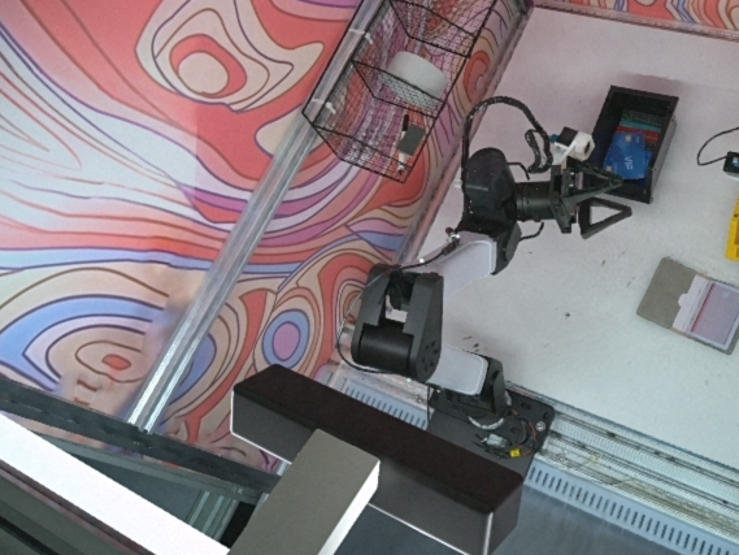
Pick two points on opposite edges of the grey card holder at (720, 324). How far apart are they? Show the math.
Real size ~ 10.1 cm
Edge pixels: (689, 339), (714, 279)
Size in the image = sqrt((714 - 689)**2 + (339 - 279)**2) = 65 px
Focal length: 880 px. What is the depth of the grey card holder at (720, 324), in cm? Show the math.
Depth = focal length * real size / size in the image = 880 * 10.1 / 65 = 136.7 cm
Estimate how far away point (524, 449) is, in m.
1.343
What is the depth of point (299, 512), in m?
0.416
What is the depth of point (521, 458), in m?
1.338
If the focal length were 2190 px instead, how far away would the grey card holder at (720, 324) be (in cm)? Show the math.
Depth = focal length * real size / size in the image = 2190 * 10.1 / 65 = 340.3 cm
